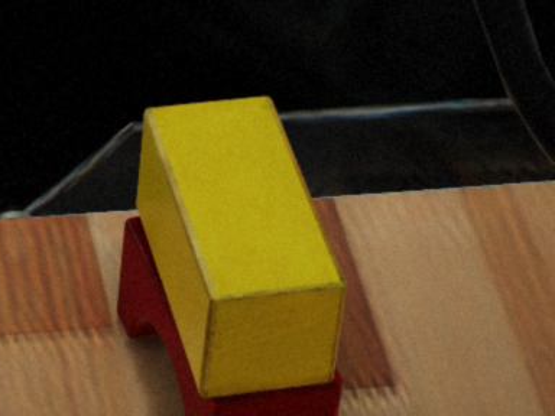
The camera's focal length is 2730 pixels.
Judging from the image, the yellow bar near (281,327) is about 66 mm long.
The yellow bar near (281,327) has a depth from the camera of 553 mm.
